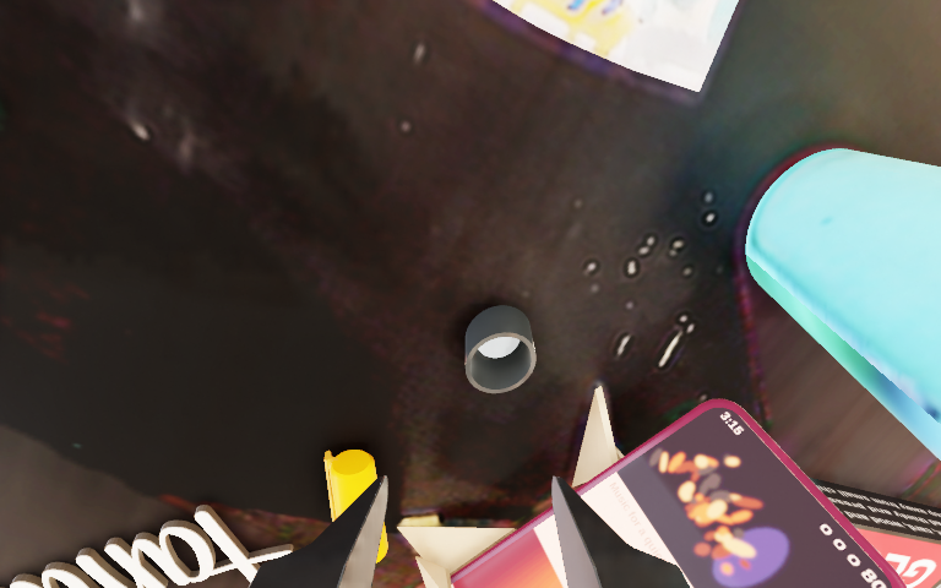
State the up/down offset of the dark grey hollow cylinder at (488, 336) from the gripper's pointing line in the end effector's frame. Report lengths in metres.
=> Jog 0.015 m up.
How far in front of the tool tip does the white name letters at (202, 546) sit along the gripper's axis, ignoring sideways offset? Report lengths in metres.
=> Approx. 0.071 m.
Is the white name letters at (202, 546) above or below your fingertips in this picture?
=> The white name letters at (202, 546) appears below the fingertips in the picture.
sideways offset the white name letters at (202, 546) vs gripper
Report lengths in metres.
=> Looks like 0.102 m to the left.
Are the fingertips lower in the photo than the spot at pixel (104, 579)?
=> No.
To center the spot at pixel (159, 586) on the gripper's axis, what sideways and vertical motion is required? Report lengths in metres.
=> Jog 0.121 m to the left and 0.091 m down.
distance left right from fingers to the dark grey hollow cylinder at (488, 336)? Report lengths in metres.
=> Probably 0.006 m to the right.
